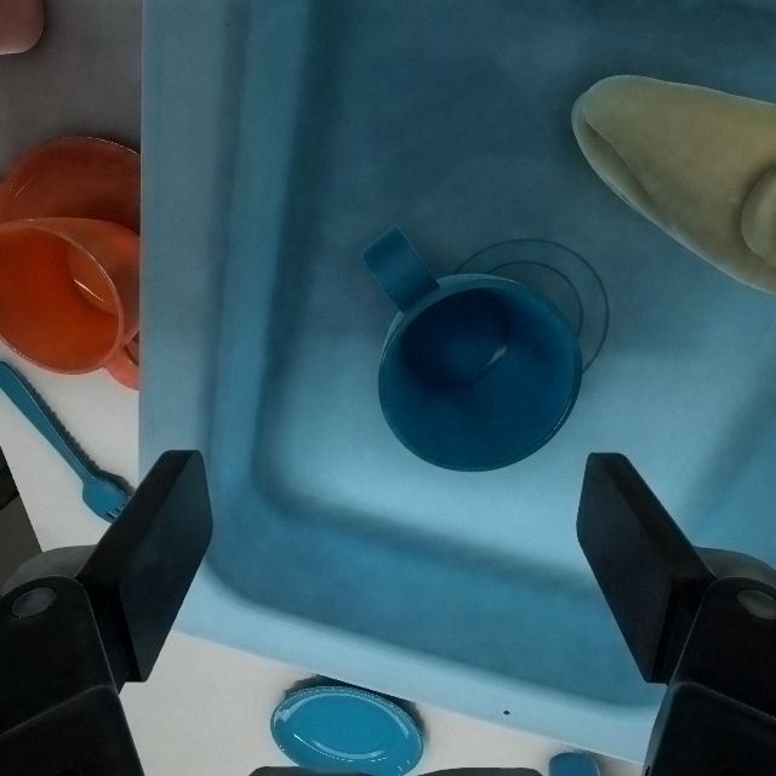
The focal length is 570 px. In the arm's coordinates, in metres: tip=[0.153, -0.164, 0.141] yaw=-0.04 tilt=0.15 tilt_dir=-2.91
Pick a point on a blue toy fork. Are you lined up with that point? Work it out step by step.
Blue toy fork: pixel (97, 492)
Going straight down, the gripper lands at: (422, 335)
Error right in the image ≈ -0.173 m
Error up in the image ≈ -0.113 m
Image right, in the arm's axes = (cos(yaw), sin(yaw)) = (cos(-0.04), sin(-0.04)) = (0.999, -0.040)
Image up, in the arm's axes = (-sin(yaw), cos(yaw)) = (0.040, 0.999)
Move = error right × image right + error up × image up = -0.173 × (0.999, -0.040) + (-0.113) × (0.040, 0.999) = (-0.177, -0.106) m
New position = tip + move = (0.153, -0.164) + (-0.177, -0.106) = (-0.024, -0.270) m
Distance to move = √((-0.177)² + (-0.106)²) = 0.206 m
Lined up (within 0.02 m)? 0.206 ≥ 0.02, so no
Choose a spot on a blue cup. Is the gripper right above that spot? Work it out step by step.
Blue cup: pixel (475, 394)
Going straight down, the gripper lands at: (422, 335)
Error right in the image ≈ 0.020 m
Error up in the image ≈ -0.020 m
Image right, in the arm's axes = (cos(yaw), sin(yaw)) = (cos(-0.04), sin(-0.04)) = (0.999, -0.040)
Image up, in the arm's axes = (-sin(yaw), cos(yaw)) = (0.040, 0.999)
Move = error right × image right + error up × image up = 0.020 × (0.999, -0.040) + (-0.020) × (0.040, 0.999) = (0.019, -0.021) m
New position = tip + move = (0.153, -0.164) + (0.019, -0.021) = (0.172, -0.185) m
Distance to move = √(0.019² + (-0.021)²) = 0.028 m
Lined up (within 0.02 m)? 0.028 ≥ 0.02, so no
